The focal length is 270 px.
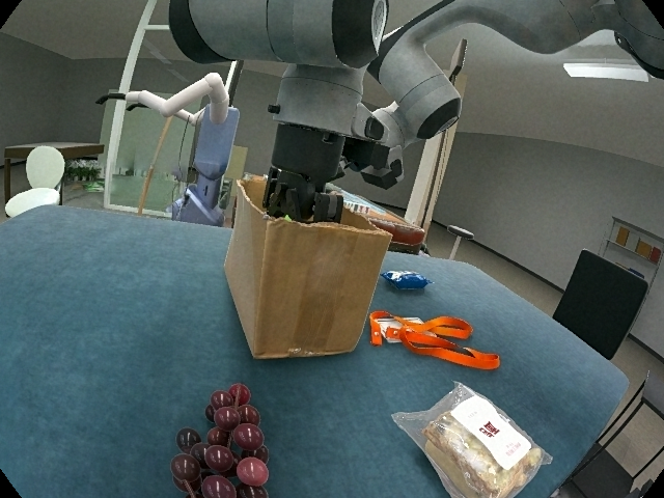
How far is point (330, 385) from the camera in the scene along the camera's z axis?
261mm

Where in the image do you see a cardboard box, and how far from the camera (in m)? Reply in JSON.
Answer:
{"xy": [273, 261], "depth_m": 0.231}

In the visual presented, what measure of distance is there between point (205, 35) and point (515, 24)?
0.345 m

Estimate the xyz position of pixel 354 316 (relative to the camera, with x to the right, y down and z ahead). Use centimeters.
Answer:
(2.5, 7.5, 29.5)

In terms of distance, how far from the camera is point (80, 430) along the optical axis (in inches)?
4.44

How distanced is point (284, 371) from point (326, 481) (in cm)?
12.8

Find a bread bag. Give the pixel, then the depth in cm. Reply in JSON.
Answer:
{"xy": [479, 468], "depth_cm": 13.2}

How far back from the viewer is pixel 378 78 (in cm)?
37.7

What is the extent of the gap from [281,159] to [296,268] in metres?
0.110

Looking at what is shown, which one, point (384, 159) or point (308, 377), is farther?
point (384, 159)

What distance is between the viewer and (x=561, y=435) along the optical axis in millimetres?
203

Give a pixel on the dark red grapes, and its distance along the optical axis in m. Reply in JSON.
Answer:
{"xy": [200, 455], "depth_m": 0.122}

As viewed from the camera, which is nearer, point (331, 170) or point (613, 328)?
point (331, 170)

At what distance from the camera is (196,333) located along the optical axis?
0.909 ft

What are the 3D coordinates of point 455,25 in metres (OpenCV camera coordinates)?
(0.184, -0.332, 0.282)

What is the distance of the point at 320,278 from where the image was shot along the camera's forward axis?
0.256 metres

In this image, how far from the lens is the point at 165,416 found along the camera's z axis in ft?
0.546

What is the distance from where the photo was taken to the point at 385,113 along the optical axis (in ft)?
1.379

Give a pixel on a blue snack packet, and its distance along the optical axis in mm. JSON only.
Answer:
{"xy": [404, 277], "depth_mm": 535}

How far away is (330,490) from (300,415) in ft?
0.255

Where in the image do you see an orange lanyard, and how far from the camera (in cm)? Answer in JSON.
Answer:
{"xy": [412, 336], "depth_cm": 36.9}

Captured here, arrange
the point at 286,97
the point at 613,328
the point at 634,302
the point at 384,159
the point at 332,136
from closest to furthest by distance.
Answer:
1. the point at 286,97
2. the point at 332,136
3. the point at 384,159
4. the point at 634,302
5. the point at 613,328
